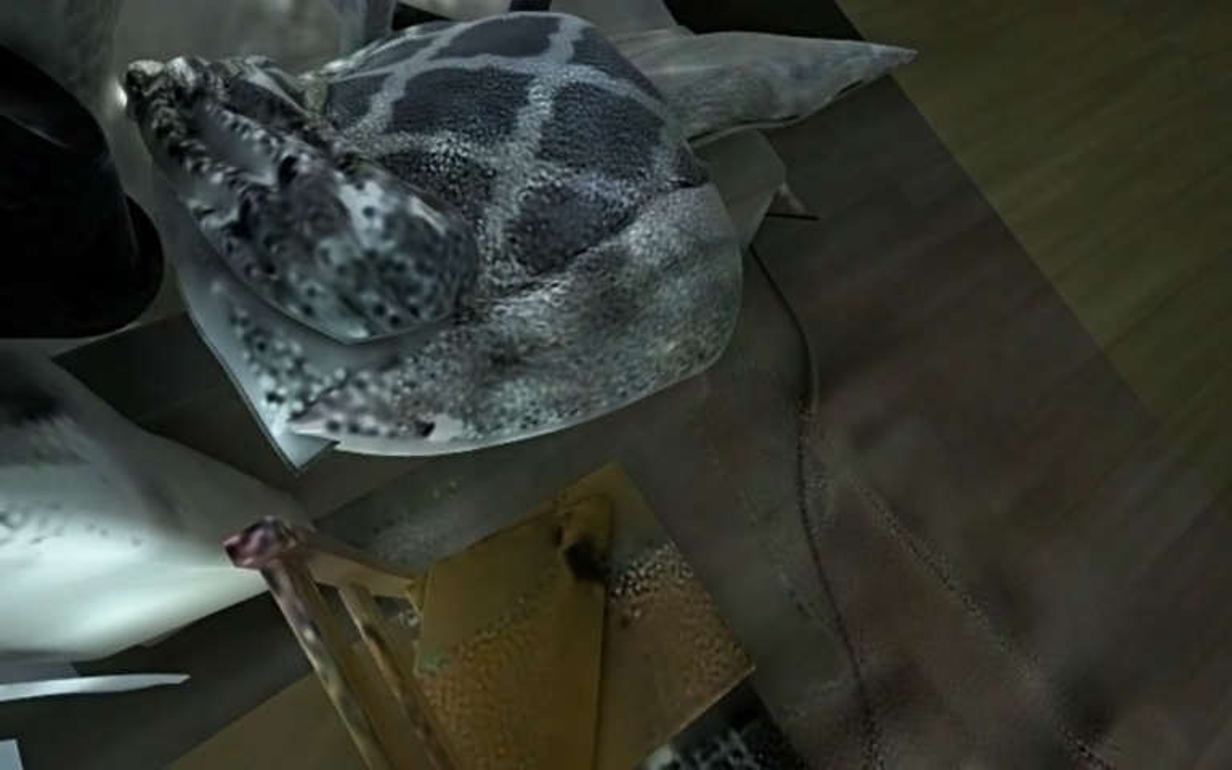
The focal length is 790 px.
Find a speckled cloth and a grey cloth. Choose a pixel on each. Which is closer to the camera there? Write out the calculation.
Speckled cloth: at (251, 122), depth ≈ 49.9 cm
Grey cloth: at (740, 71), depth ≈ 68.8 cm
Compare the depths: 49.9 < 68.8
Closer: speckled cloth
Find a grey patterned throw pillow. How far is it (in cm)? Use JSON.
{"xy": [575, 255], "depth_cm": 54.9}
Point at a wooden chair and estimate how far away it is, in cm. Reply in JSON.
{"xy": [592, 600], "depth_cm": 83.0}
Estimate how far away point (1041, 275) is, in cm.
175.6
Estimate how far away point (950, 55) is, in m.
1.932
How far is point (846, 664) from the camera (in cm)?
129.0
